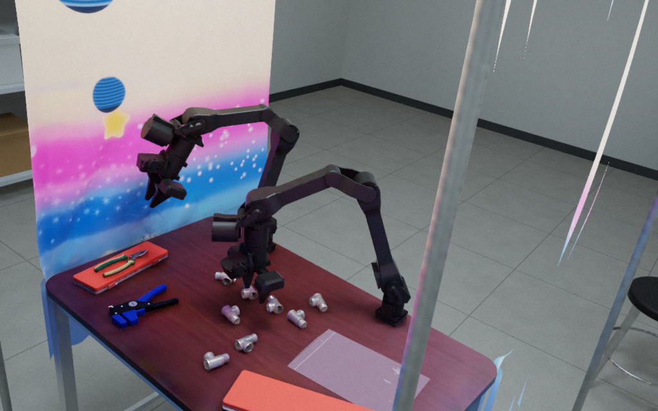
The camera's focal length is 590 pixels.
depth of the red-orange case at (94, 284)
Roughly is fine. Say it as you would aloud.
five feet
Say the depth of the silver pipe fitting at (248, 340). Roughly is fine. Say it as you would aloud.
four feet
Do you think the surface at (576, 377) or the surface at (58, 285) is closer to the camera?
the surface at (58, 285)
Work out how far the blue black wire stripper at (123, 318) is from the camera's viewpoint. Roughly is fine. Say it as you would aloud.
five feet
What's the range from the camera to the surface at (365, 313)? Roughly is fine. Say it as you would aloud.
five feet
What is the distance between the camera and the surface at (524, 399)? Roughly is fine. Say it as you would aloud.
eight feet
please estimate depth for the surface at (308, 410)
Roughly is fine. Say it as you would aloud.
four feet
